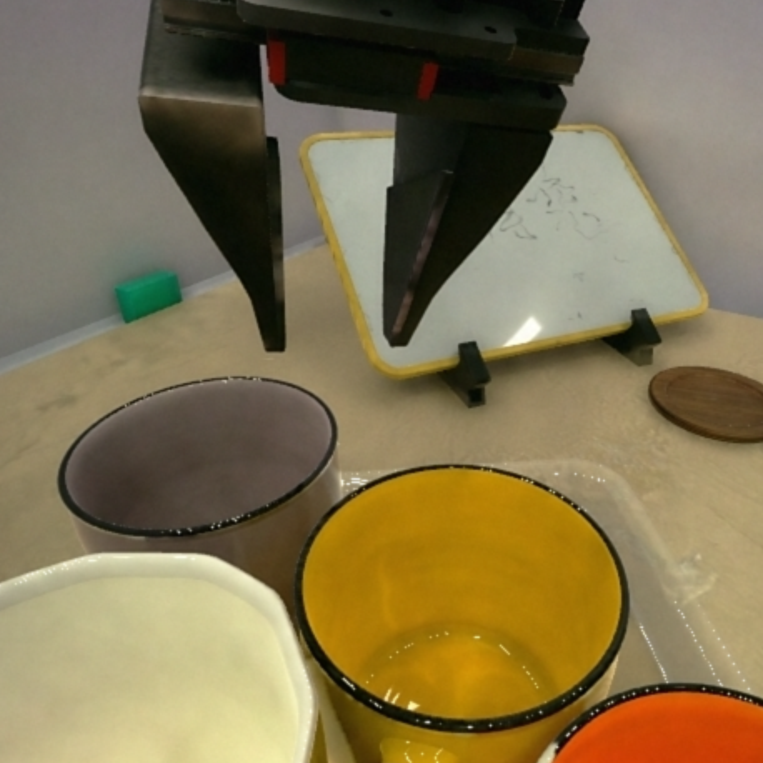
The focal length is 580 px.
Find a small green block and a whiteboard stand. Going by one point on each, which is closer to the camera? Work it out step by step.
Small green block: pixel (150, 290), depth ≈ 50.0 cm
Whiteboard stand: pixel (472, 380), depth ≈ 37.5 cm
Depths: 37.5 < 50.0
Closer: whiteboard stand
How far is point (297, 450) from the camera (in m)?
0.249
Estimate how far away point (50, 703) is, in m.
0.129
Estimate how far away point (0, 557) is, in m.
0.270
